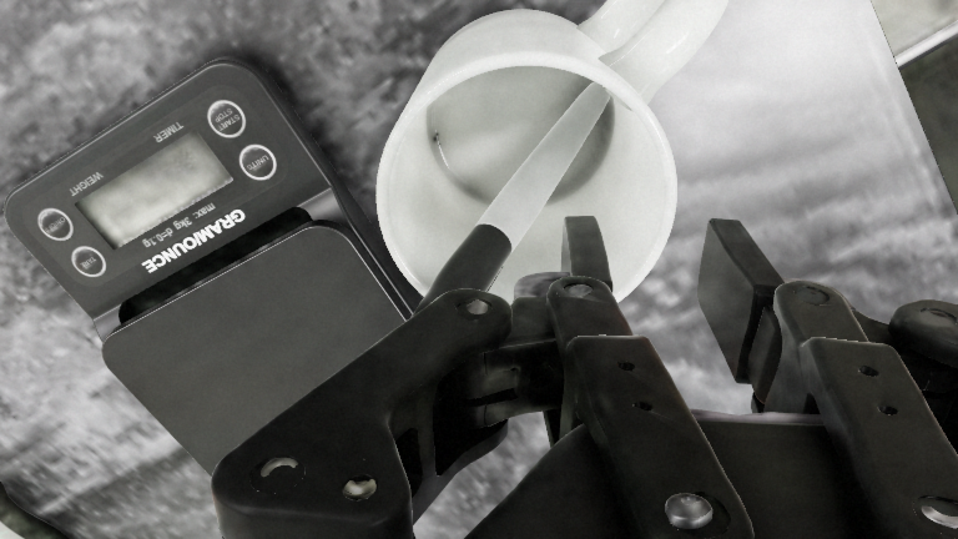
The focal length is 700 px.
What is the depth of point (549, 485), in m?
0.084
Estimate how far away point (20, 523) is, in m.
0.372
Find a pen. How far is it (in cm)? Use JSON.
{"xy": [548, 165], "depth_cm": 22.4}
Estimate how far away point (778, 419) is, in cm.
9.7
